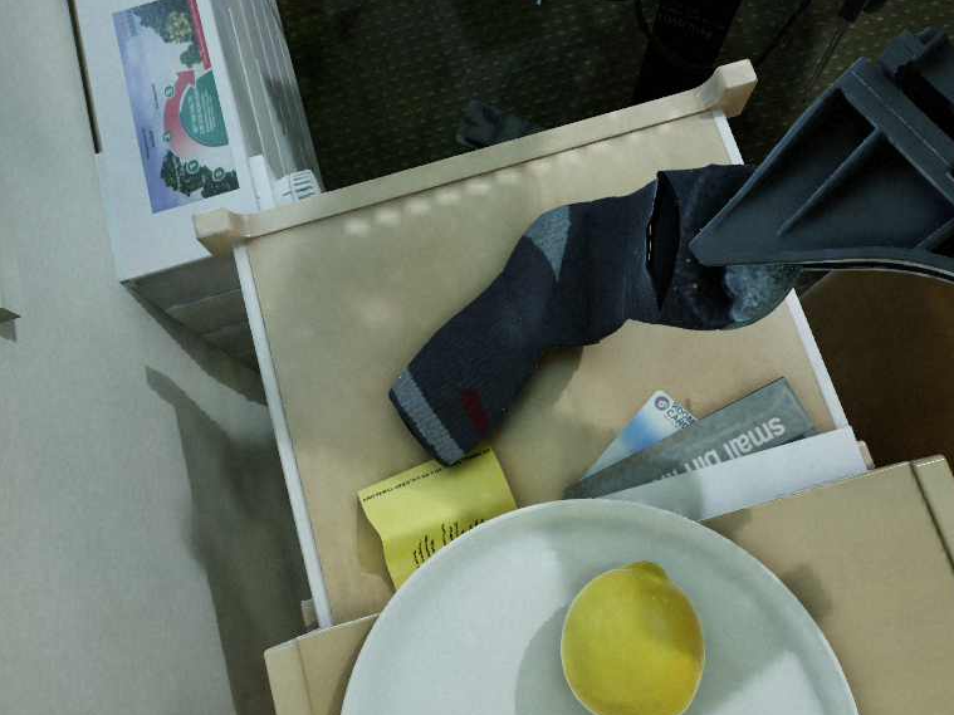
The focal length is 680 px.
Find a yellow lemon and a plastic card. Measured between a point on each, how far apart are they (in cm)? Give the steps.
Yellow lemon: pixel (636, 630), depth ≈ 30.2 cm
Plastic card: pixel (663, 421), depth ≈ 42.2 cm
Difference in the image plane ≈ 10.2 cm
Depth difference = 42.2 - 30.2 = 12.0 cm
Total distance = sqrt(difference in the image plane^2 + depth difference^2) = sqrt(10.2^2 + 12.0^2) = 15.7 cm
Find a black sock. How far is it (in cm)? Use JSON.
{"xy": [551, 273], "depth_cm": 42.3}
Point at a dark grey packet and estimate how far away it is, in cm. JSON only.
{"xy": [732, 430], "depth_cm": 41.6}
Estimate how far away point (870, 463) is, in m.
0.440
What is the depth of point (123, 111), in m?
0.579
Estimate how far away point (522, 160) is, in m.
0.459
